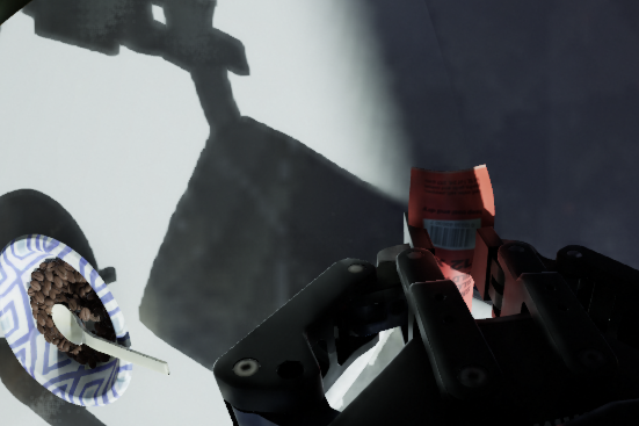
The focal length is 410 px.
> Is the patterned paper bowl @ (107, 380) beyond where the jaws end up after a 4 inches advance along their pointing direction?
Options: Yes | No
No
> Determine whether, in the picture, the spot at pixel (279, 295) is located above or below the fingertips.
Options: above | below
below
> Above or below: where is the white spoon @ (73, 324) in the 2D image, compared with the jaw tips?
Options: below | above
below
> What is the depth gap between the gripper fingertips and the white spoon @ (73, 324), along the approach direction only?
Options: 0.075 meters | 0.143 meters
0.075 meters
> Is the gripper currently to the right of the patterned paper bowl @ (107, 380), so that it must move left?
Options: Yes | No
Yes
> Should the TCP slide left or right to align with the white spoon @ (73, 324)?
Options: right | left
left
